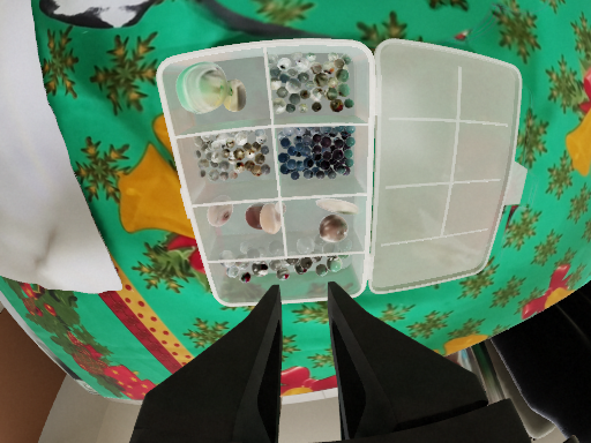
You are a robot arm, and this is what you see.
(1) Which is nearer in depth, point (x=62, y=287) or the glossy brown bead @ (x=333, y=231)?
Solution: glossy brown bead @ (x=333, y=231)
(2) Is point (x=102, y=374) more remote from the camera than point (x=13, y=173)?
Solution: Yes.
(3) how far is it point (x=13, y=173) to the glossy brown bead @ (x=333, y=231)
I need it in millimetres. Digits only.
Solution: 232
(4) Judging from the image, how far is point (x=510, y=369) from point (x=89, y=136)? I need it in millimetres. Digits only.
Solution: 698
(5) From where the camera stands, is point (x=510, y=369) or point (x=89, y=136) closer?
Solution: point (x=89, y=136)
(6) Please determine how far apart point (x=62, y=287) and point (x=263, y=361) are. I need it in millimetres. Digits only.
Solution: 231
(7) Is point (x=227, y=347) less than 78 mm out from the lens?
Solution: Yes.
(8) If you stretched a string from point (x=227, y=347) straight to point (x=102, y=374), how long would it be? I need it in millimetres. Digits only.
Solution: 357
